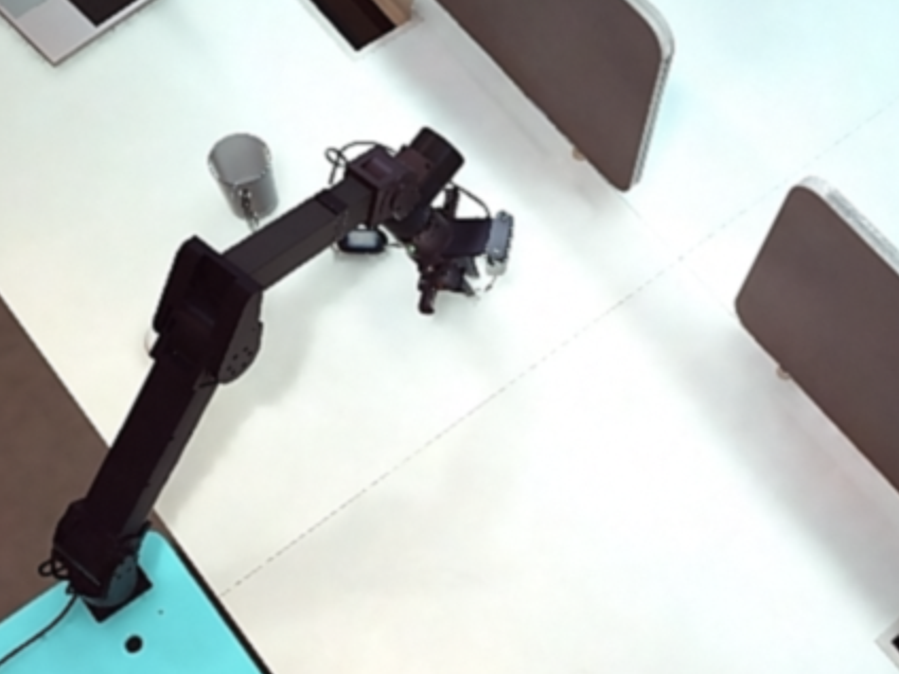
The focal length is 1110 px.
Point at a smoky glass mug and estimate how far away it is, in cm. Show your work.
Pixel: (234, 176)
Edge pixels: (227, 136), (267, 216)
Apparent size = √((267 − 227)² + (216 − 136)²) = 89 px
Actual size ≈ 11.1 cm
Distance = focal length × actual size / apparent size = 1110 × 11.1 / 89 = 138.4 cm
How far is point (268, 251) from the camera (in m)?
1.034
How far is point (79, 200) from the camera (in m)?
1.411
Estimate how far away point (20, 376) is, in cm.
210.9
